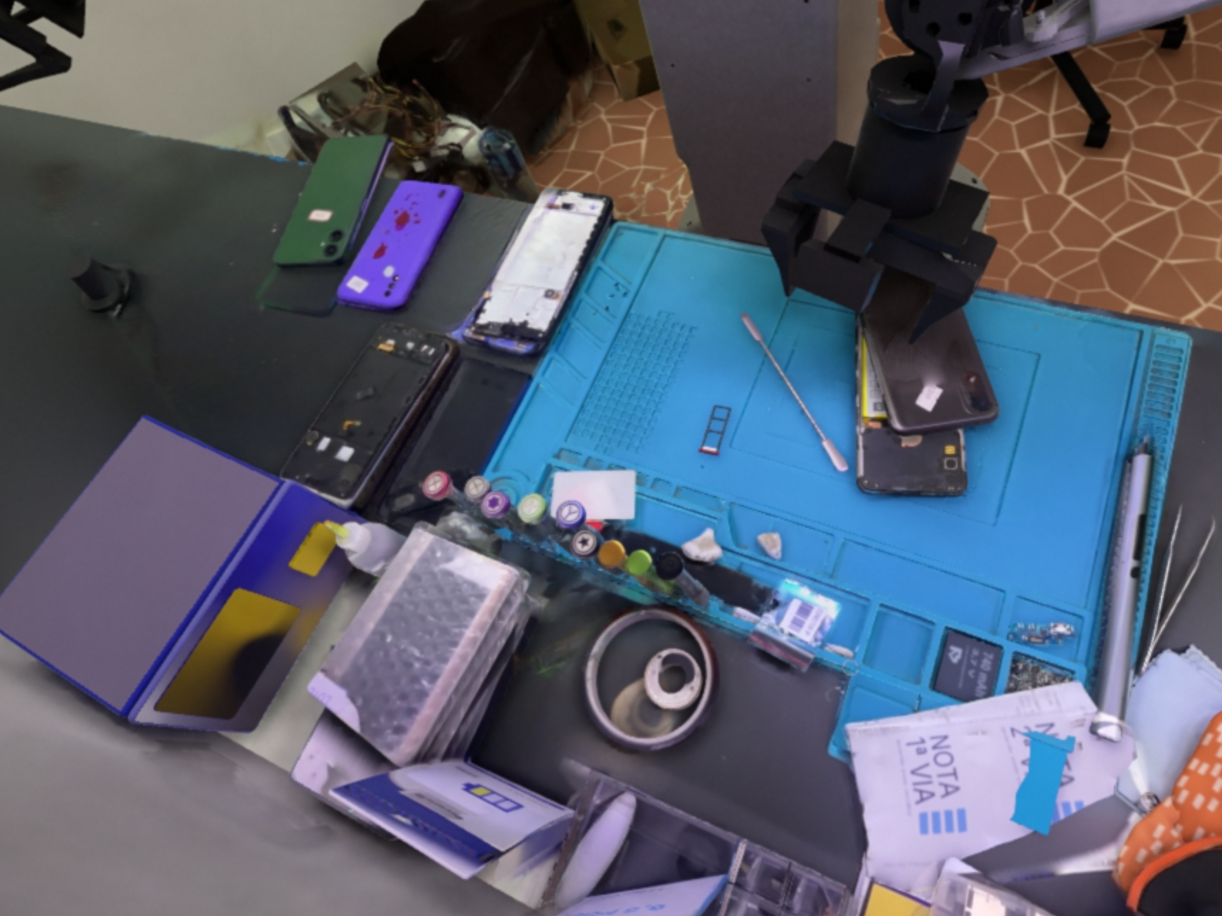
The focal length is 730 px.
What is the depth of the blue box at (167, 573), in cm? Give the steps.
Physical span ≈ 18.6 cm
Edge pixels: (66, 512), (301, 653)
Apparent span = sqrt((301 - 66)^2 + (653 - 512)^2) = 274 px
Depth = focal length * physical span / apparent span = 730 * 18.6 / 274 = 49.6 cm
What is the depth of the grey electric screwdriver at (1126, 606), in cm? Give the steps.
Physical span ≈ 19.8 cm
Edge pixels: (1104, 739), (1155, 436)
Apparent span = sqrt((1155 - 1104)^2 + (739 - 436)^2) = 307 px
Depth = focal length * physical span / apparent span = 730 * 19.8 / 307 = 47.1 cm
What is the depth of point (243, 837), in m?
0.37
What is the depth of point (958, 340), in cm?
53.5
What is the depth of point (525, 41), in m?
1.78
